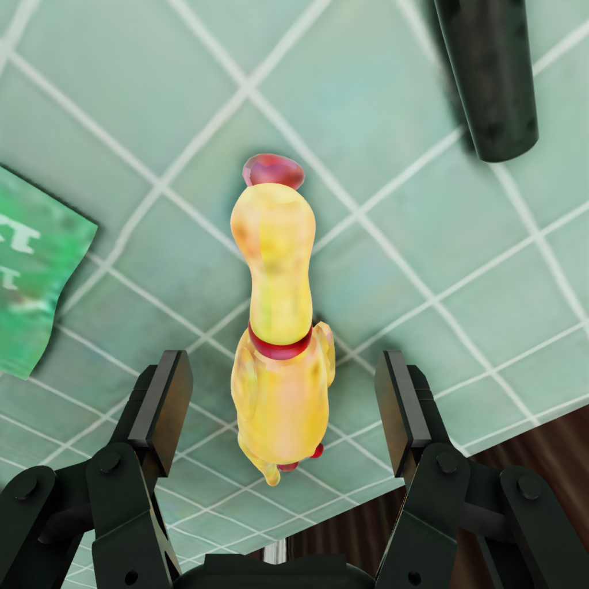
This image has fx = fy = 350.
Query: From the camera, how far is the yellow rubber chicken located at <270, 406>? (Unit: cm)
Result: About 11.3cm
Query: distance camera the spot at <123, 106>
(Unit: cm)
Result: About 9.5cm
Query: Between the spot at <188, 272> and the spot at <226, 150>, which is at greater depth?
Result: The spot at <188, 272>
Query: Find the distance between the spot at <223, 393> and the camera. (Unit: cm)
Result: About 16.4cm
